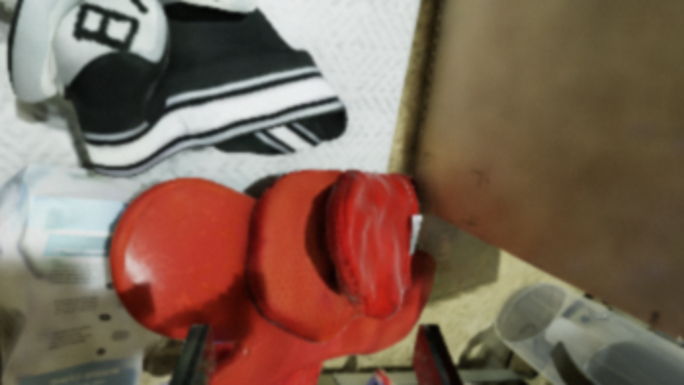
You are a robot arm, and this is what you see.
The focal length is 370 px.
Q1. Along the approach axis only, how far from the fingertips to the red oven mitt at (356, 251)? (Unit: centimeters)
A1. 10.7cm

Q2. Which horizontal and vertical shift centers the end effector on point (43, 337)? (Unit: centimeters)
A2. left by 18.5cm; down by 7.8cm

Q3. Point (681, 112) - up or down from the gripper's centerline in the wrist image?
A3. up

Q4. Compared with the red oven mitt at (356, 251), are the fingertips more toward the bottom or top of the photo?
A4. bottom

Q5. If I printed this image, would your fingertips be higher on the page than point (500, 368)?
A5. yes

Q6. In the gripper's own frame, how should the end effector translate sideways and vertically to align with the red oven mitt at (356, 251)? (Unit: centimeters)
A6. right by 3.2cm; down by 3.0cm

